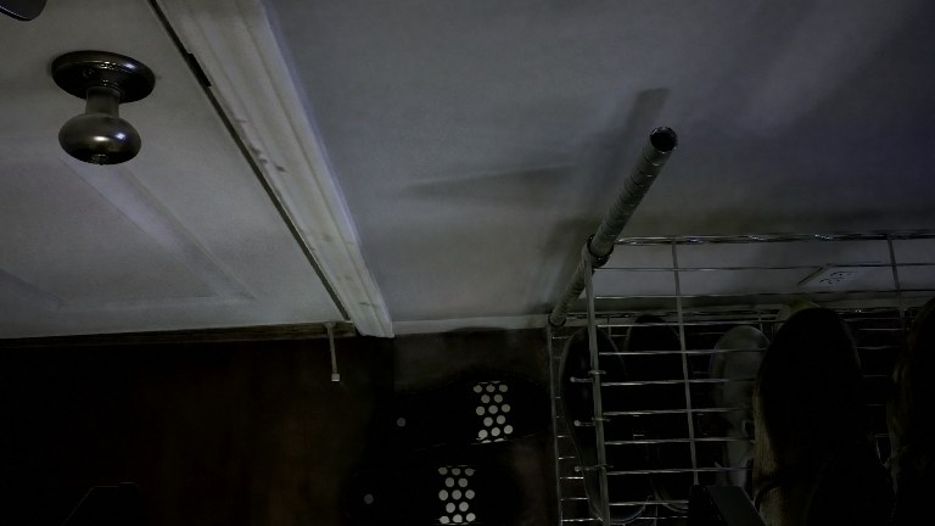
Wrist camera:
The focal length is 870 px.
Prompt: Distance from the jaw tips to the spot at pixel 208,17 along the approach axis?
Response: 39.7 cm

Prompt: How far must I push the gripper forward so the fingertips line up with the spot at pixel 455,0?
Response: 41.2 cm

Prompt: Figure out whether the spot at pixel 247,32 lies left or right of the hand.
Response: left

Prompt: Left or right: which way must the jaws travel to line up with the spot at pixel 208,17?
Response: left

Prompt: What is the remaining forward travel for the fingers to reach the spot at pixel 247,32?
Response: 40.9 cm

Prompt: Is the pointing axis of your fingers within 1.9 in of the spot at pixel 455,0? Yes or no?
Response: no

